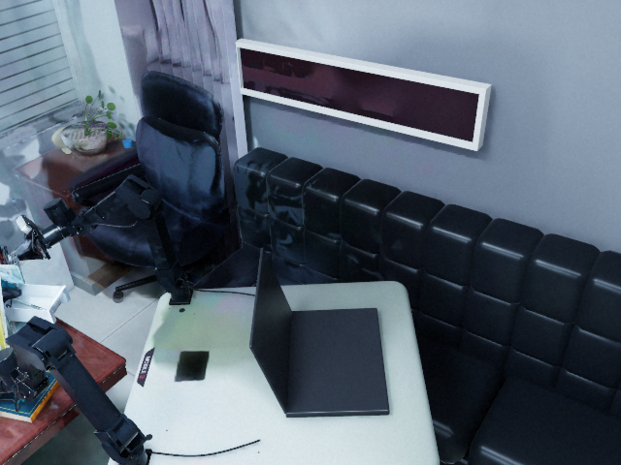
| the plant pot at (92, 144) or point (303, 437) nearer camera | Point (303, 437). |
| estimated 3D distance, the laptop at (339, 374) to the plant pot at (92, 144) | 1.97 m. |
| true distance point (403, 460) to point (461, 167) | 1.12 m. |
